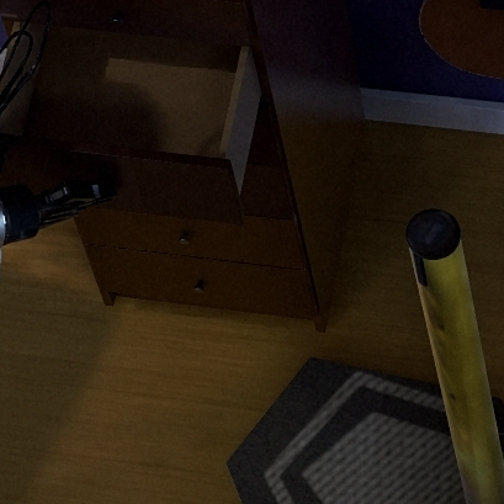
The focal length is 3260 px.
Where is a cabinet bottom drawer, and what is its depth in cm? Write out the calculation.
Pixel: (173, 284)
Opposite edges: (93, 270), (312, 290)
Apparent span = √((312 - 93)² + (290 - 270)²) = 220 px
Physical span ≈ 35.6 cm
Distance = focal length × physical span / apparent span = 3260 × 35.6 / 220 = 527.5 cm
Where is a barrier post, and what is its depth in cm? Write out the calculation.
Pixel: (487, 463)
Opposite edges: (434, 362), (482, 353)
Apparent span = √((482 - 434)² + (362 - 353)²) = 49 px
Physical span ≈ 6.8 cm
Distance = focal length × physical span / apparent span = 3260 × 6.8 / 49 = 452.4 cm
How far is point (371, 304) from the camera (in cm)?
526.6
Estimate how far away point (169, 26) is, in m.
4.391
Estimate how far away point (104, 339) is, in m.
5.307
